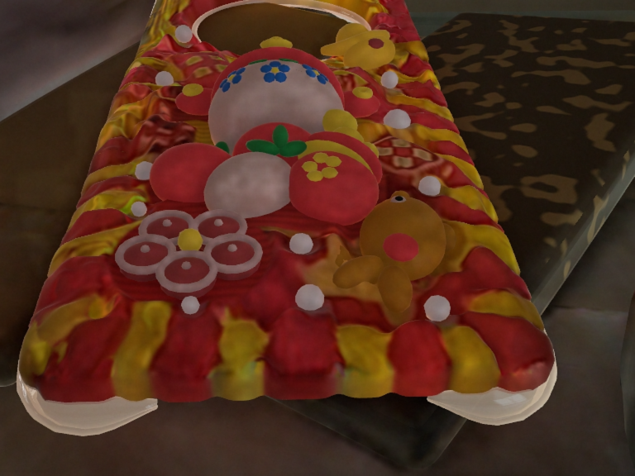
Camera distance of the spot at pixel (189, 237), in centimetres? 10.1 centimetres.
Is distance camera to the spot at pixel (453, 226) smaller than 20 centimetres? Yes.
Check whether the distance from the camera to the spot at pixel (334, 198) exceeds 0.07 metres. Yes.
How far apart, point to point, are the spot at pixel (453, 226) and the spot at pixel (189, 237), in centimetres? 4.2 centimetres.
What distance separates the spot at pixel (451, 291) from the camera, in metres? 0.103 metres.
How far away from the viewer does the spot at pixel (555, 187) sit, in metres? 0.133 metres.
